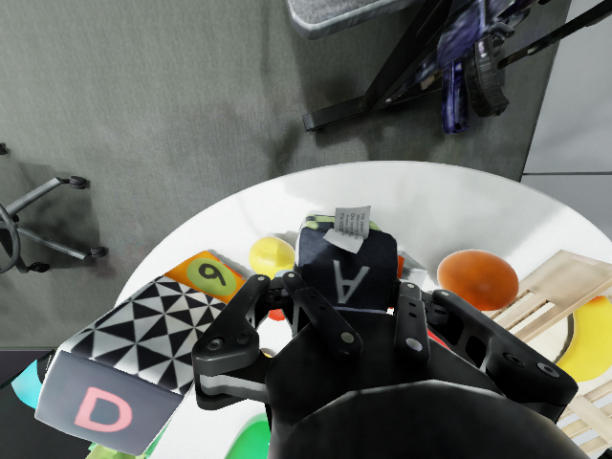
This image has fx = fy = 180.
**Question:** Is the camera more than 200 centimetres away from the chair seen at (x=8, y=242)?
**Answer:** No

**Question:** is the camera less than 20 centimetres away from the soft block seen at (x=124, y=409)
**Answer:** Yes

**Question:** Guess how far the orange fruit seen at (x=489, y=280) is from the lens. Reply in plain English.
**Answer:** 18.7 centimetres, roughly.

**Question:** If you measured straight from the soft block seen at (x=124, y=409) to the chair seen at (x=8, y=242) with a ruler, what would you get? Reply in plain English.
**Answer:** roughly 163.3 centimetres

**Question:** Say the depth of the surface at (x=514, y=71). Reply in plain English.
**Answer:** 78.3 centimetres, roughly.

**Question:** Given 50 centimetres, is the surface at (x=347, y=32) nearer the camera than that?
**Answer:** No

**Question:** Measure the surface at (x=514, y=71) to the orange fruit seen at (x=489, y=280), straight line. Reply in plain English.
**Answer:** Best guess: 120.3 centimetres.

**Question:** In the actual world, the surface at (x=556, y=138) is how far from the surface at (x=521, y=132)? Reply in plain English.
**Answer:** approx 12.0 centimetres

